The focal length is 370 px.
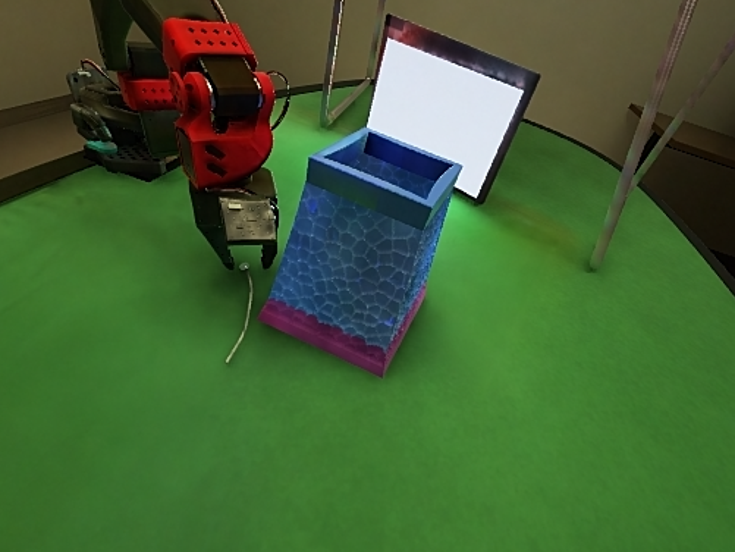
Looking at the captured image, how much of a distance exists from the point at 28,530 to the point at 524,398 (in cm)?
35.1

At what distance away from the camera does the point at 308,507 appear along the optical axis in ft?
0.762

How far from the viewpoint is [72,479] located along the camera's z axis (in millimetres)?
226

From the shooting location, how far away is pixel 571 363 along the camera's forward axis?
0.376 meters

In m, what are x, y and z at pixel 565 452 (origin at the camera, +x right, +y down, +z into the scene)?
(0.169, 0.150, 0.292)

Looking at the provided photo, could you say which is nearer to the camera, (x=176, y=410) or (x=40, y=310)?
(x=176, y=410)

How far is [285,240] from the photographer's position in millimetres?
446

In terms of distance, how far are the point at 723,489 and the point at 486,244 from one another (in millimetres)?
361

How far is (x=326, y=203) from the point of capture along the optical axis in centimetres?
27.4

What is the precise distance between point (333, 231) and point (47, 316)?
23.1cm

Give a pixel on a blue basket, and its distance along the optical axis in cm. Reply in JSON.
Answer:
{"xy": [352, 291], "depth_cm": 29.6}

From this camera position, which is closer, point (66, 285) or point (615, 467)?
point (615, 467)

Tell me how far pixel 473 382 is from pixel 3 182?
0.496 metres

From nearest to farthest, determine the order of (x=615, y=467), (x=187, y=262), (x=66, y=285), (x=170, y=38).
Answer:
(x=170, y=38) → (x=615, y=467) → (x=66, y=285) → (x=187, y=262)

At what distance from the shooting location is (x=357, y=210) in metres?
0.263

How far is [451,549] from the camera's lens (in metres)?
0.225

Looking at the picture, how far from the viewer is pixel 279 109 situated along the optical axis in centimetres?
76.3

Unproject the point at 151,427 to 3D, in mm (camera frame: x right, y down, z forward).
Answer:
(-143, 104, 256)
